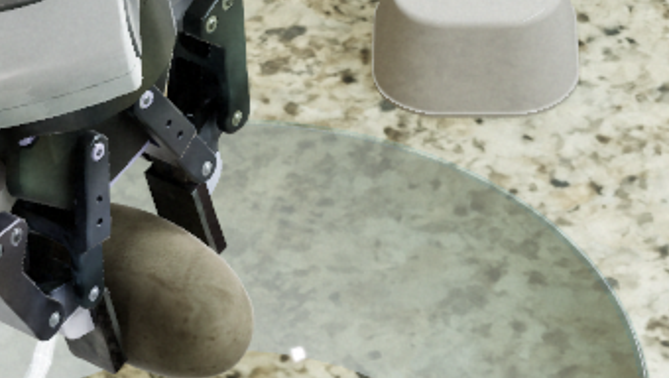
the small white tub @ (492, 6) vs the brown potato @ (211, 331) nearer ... brown potato
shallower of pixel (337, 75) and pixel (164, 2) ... pixel (164, 2)
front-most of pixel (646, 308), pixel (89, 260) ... pixel (89, 260)
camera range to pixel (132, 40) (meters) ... 1.24
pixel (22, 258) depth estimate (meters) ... 1.34
